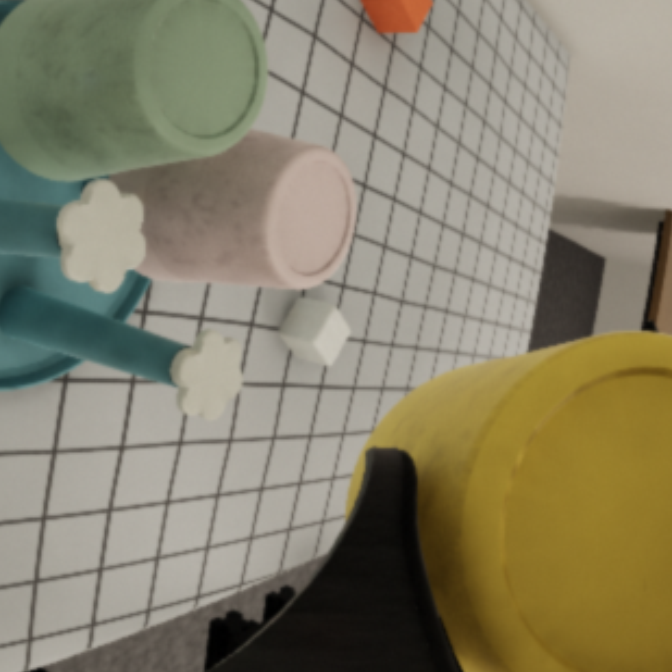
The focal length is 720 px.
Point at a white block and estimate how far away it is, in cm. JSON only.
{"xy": [318, 320], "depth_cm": 48.0}
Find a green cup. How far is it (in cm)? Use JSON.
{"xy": [92, 88], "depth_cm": 20.2}
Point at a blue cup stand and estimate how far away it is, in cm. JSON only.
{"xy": [9, 309], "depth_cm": 31.1}
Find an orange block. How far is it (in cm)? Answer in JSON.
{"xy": [407, 3], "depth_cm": 47.6}
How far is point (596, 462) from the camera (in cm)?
8.9
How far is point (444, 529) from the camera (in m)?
0.092
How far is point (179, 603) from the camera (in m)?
0.465
